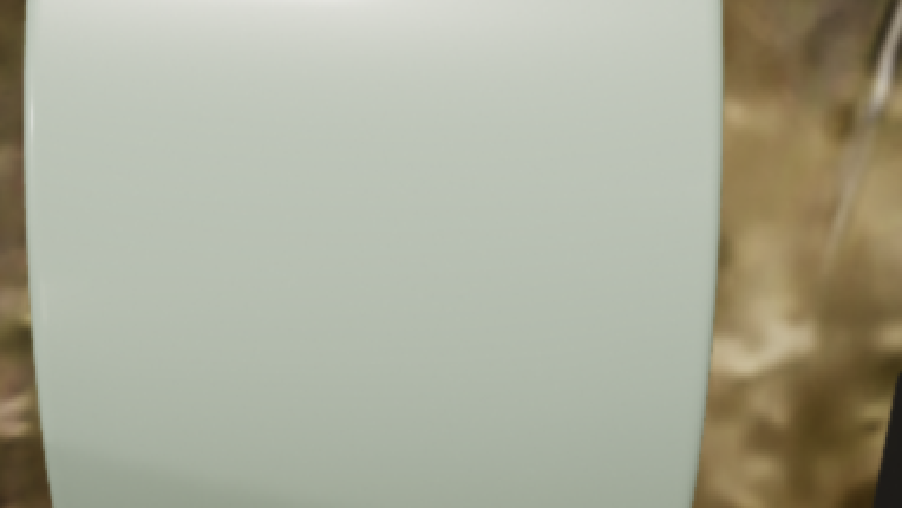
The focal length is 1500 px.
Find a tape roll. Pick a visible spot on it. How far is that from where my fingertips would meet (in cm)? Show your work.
Where the fingertips would meet: pixel (292, 449), depth ≈ 10.6 cm
Tape roll: pixel (430, 17), depth ≈ 10.2 cm
Forward = object depth − fingertip depth = 10.2 − 10.6 = -0.4 cm
Right of the fingertips ≈ 1.0 cm
Down from the fingertips ≈ -3.0 cm
Total distance = √(forward² + right² + down²) = √((-0.4)² + 1.0² + (-3.0)²) = 3.2 cm
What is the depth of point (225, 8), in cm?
10.2
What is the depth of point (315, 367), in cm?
10.5
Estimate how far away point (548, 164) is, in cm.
10.2
